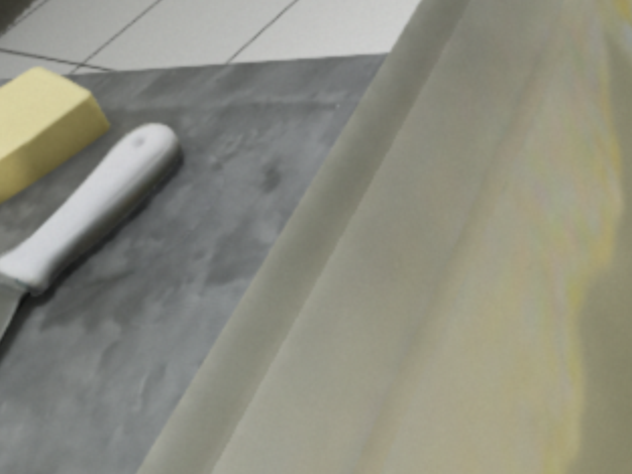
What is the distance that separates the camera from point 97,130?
0.620 metres

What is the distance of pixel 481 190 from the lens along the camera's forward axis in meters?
0.206

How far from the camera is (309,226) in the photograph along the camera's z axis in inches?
7.01

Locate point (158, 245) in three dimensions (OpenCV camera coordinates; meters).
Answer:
(-0.073, 0.004, 0.520)

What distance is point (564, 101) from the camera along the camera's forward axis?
233 mm

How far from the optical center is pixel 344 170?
0.186 meters

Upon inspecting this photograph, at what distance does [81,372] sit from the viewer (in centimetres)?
47.1

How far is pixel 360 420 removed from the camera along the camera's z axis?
171 mm

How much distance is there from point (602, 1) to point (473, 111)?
0.070m

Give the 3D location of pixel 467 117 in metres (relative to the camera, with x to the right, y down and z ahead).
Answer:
(0.029, -0.023, 0.206)

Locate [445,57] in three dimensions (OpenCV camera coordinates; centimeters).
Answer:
(2.5, -3.4, 20.3)

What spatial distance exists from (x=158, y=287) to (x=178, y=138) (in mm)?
120

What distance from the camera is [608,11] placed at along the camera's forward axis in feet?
0.846

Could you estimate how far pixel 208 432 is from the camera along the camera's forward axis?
152 millimetres
